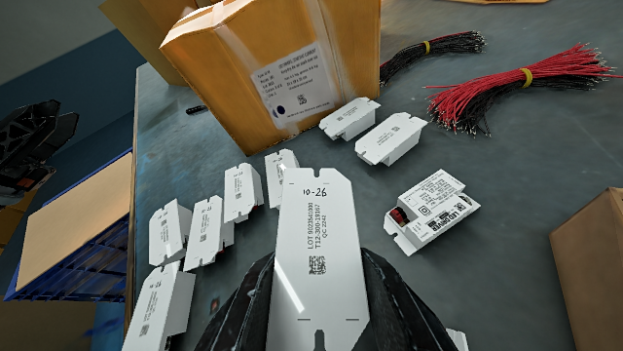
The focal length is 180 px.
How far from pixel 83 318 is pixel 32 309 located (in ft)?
0.701

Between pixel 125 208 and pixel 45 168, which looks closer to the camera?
pixel 45 168

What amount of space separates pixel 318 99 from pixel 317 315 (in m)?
0.255

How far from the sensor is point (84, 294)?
0.656 metres

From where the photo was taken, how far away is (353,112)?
0.253 meters

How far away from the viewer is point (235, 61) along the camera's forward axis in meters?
0.204

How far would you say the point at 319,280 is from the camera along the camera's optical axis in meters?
0.079

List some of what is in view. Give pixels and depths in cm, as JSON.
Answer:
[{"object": "loose white box", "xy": [361, 115], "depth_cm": 24.5}]

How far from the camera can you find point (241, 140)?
27.7 cm

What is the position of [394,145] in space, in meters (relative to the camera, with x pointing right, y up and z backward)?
(0.092, 0.033, -0.202)

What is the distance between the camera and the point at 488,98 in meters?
0.230

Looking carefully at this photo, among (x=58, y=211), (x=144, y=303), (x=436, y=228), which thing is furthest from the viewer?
(x=58, y=211)

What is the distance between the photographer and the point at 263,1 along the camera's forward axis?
6.86 inches

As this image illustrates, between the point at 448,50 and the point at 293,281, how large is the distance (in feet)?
1.380

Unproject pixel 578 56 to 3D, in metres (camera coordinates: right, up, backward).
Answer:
(0.311, 0.139, -0.212)

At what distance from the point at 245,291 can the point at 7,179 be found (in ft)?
1.083

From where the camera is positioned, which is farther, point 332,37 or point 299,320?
point 332,37

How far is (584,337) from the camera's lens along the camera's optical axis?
0.348ft
